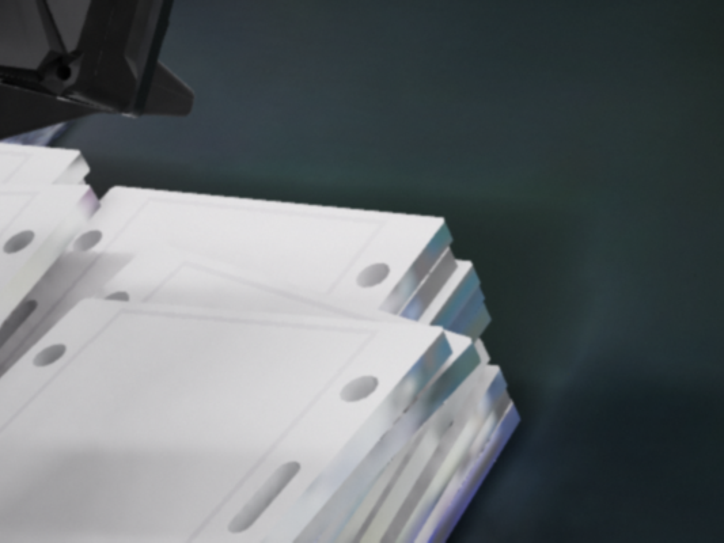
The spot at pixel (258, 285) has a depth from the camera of 0.480 m.
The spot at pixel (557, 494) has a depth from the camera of 0.506 m.
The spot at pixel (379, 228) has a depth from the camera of 0.490 m.
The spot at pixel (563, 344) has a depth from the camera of 0.547 m.
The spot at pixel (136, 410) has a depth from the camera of 0.442 m.
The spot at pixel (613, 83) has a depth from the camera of 0.629 m.
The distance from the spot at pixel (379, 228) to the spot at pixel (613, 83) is 0.161 m.
